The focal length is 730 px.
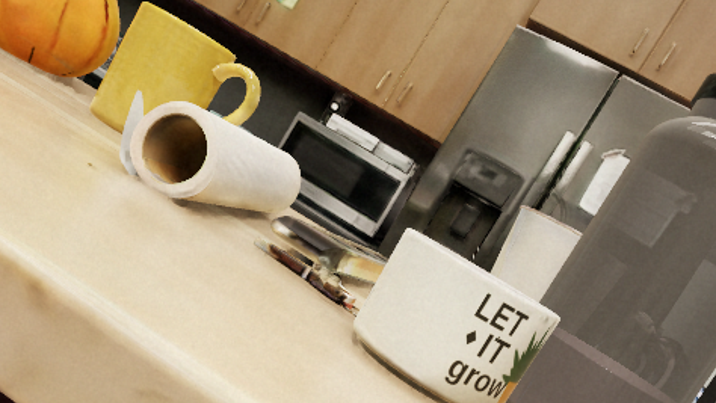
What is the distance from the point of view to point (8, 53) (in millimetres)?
671

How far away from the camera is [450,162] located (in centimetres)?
250.2

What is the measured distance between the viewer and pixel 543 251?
1.983 feet

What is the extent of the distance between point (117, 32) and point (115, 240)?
1.709 feet

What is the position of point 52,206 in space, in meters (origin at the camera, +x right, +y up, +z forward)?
(-0.111, -0.002, 0.257)

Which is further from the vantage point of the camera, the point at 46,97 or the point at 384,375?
the point at 46,97

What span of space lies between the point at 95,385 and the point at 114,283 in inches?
1.38

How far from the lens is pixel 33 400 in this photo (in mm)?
193

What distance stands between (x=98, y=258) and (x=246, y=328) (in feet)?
0.183

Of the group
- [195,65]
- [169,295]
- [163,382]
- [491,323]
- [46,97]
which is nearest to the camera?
[163,382]

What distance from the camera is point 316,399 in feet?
0.721

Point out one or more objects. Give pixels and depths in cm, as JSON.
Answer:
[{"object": "grey water bottle", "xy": [614, 331], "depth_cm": 36.1}, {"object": "white container", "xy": [416, 337], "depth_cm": 30.3}, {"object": "white paper roll", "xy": [246, 165], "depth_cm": 45.8}, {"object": "small black spirit level", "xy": [310, 236], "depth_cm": 45.1}, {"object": "orange pumpkin", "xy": [17, 17], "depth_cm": 65.0}]

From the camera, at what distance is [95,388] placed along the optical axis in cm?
19.1

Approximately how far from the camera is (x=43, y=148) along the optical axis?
345 millimetres

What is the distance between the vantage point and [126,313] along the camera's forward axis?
7.74 inches

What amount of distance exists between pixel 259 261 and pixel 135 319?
187mm

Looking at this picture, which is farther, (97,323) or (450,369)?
(450,369)

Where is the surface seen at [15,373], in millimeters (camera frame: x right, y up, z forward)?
(-95, -48, 195)
